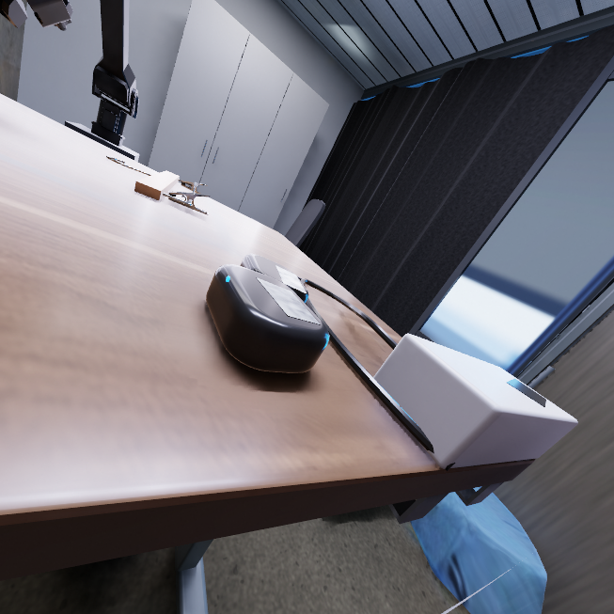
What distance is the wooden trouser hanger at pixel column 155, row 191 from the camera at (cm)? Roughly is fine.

33

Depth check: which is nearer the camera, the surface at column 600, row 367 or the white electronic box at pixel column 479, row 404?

white electronic box at pixel column 479, row 404

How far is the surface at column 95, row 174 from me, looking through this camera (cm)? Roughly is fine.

30

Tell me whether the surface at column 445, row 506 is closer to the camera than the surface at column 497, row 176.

Yes

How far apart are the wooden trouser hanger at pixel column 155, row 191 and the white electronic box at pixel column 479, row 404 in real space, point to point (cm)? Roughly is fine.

38

